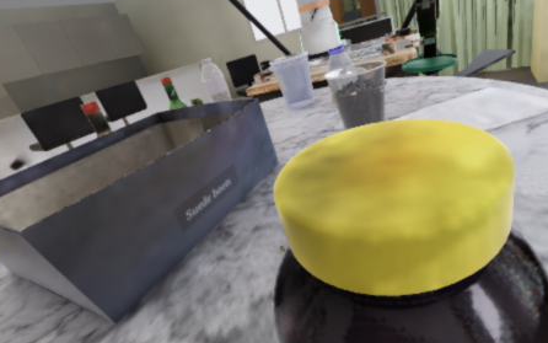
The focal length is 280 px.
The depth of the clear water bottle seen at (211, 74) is 80 centimeters.
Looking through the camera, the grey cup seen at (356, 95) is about 39 centimeters away.
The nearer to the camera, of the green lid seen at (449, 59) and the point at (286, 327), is the point at (286, 327).
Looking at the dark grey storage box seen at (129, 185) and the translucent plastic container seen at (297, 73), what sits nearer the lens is the dark grey storage box.
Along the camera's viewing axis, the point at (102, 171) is 52 centimeters out.
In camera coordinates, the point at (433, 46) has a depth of 44 centimeters.
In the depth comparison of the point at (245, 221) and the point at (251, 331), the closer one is the point at (251, 331).
